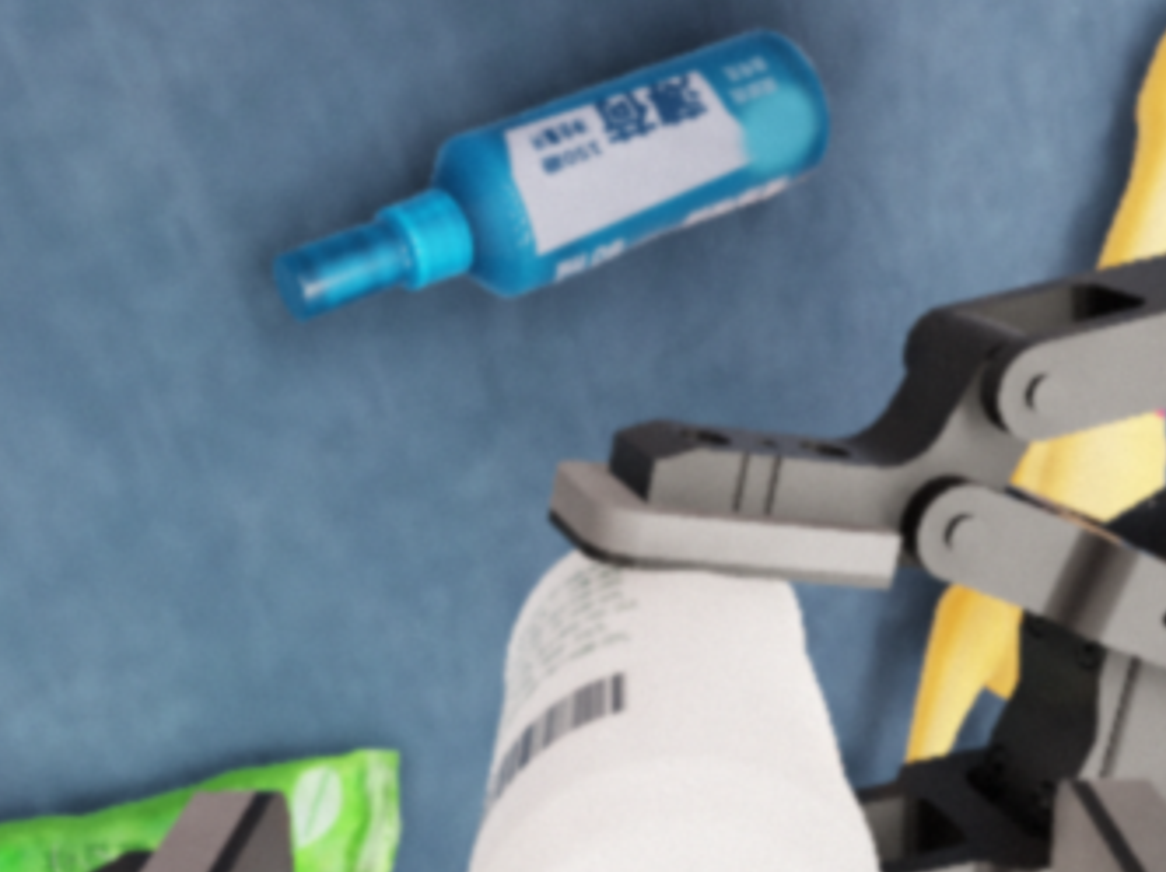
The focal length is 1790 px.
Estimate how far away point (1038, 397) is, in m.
0.208
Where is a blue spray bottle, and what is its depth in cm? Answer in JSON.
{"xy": [744, 141], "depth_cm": 48.6}
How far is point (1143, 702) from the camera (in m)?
0.231
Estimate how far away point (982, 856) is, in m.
0.229
